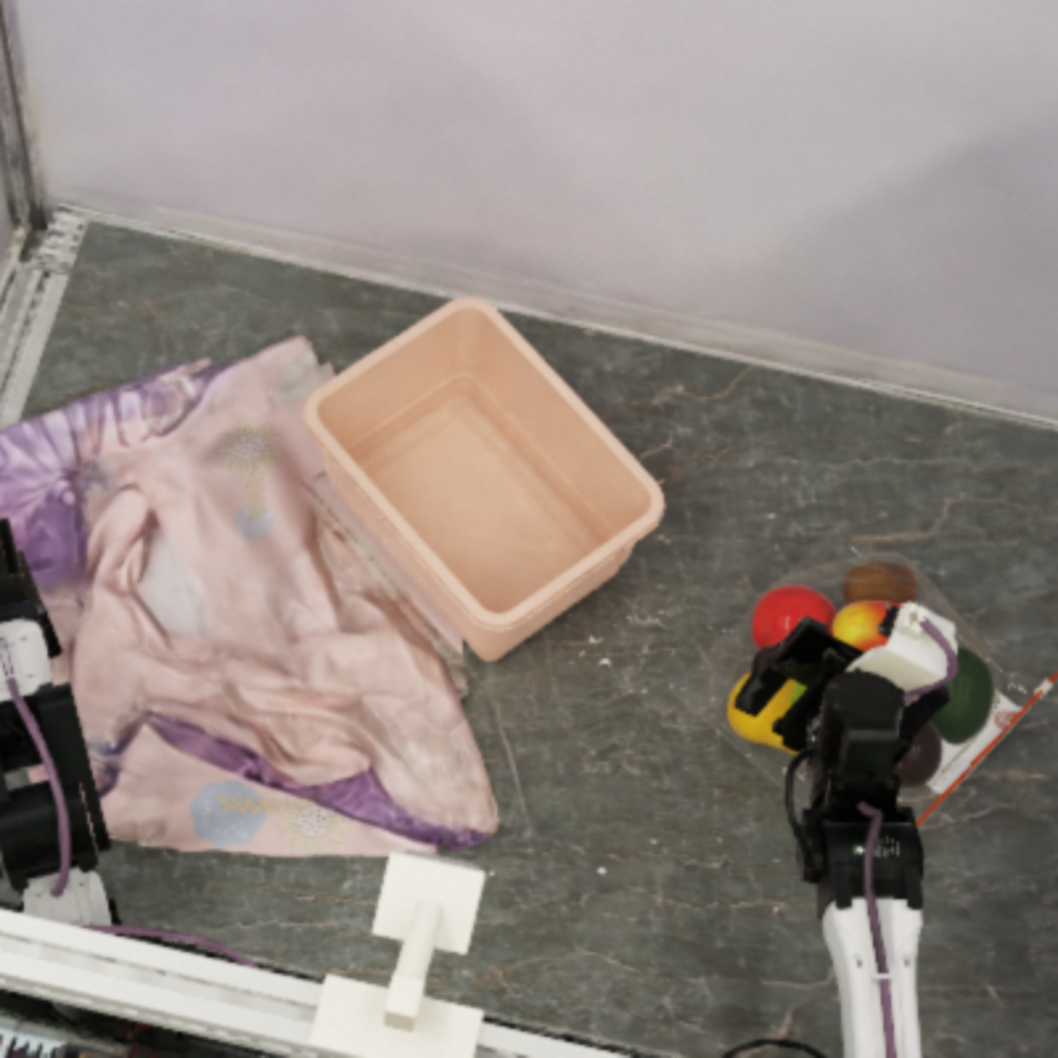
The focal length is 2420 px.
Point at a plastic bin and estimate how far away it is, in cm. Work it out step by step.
Location: (509, 482)
Edges: (377, 349), (587, 592)
Size in pixels = sqrt((587 - 377)**2 + (592 - 349)**2) = 321 px
Real size ~ 29.8 cm
Depth = focal length * real size / size in pixels = 2420 * 29.8 / 321 = 224.7 cm
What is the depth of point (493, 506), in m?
2.348
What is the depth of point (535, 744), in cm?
224.2
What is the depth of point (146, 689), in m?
2.242
